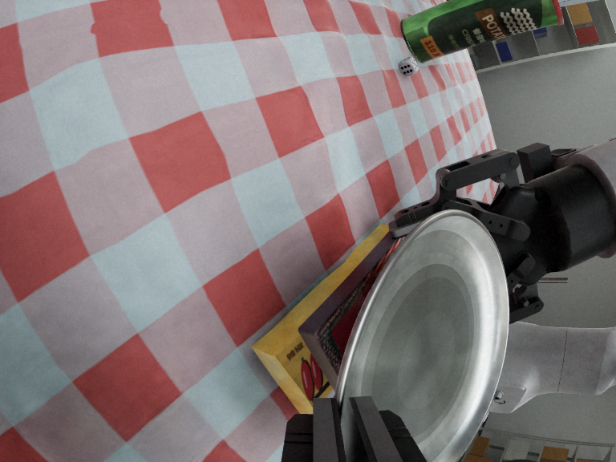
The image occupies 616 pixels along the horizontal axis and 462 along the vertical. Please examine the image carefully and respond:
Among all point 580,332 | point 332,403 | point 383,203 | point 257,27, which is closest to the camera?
point 332,403

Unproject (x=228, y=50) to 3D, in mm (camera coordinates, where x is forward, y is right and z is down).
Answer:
(165, -48, -108)

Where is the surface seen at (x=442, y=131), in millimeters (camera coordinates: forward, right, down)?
(386, 180, -133)

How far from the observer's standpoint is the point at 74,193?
0.359 feet

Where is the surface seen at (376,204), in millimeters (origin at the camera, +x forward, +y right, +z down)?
(262, 58, -23)

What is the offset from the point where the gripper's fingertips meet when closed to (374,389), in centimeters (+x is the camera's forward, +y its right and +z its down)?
(3.1, 1.5, 0.2)

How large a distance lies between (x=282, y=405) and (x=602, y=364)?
46.6cm

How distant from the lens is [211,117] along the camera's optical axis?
0.158m

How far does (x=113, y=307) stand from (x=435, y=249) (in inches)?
5.73

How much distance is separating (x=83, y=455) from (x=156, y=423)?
43 millimetres

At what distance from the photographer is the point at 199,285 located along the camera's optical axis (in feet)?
0.492

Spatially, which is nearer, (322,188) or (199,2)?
(199,2)

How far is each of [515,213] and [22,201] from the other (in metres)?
0.280

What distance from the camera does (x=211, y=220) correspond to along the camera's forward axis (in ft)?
0.516

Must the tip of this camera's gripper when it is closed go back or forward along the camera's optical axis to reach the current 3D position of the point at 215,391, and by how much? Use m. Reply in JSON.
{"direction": "forward", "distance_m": 0.074}

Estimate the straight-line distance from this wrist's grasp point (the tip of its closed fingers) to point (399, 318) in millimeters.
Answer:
54

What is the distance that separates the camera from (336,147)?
0.223 metres

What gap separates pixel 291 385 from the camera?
0.549 feet

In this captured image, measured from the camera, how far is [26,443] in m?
0.076

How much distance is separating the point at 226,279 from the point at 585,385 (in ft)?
1.719

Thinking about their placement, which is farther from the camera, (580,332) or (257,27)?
(580,332)

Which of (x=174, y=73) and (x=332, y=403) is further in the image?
(x=174, y=73)

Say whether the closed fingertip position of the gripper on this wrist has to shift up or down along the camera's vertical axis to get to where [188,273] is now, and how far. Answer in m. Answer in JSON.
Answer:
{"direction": "up", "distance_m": 0.038}

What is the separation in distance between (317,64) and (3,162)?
20.6 cm

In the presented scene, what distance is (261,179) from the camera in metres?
0.180

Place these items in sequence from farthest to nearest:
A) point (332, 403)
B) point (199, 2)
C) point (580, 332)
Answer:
point (580, 332)
point (199, 2)
point (332, 403)

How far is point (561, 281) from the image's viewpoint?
0.841 meters
